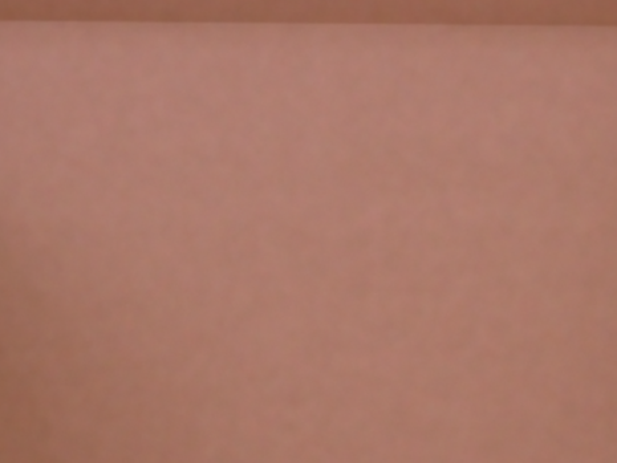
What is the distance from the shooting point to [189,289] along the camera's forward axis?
0.252ft

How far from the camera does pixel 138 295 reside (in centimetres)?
7.7

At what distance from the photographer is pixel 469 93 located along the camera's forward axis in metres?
0.072

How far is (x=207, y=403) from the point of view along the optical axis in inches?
3.10

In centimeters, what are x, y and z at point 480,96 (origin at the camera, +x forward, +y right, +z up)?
(7.2, 0.7, 0.5)

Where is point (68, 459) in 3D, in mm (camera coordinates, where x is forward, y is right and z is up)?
(81, -10, -10)

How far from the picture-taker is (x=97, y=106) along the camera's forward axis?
0.243 feet

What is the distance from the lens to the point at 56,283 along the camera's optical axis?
3.04 inches

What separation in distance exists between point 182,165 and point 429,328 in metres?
0.012

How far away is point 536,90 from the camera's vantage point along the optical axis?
0.072 meters

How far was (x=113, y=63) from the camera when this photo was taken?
0.240ft

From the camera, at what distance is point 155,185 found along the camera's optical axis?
0.246 feet

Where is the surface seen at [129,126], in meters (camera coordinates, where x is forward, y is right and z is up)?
(0.074, -0.007, 0.004)
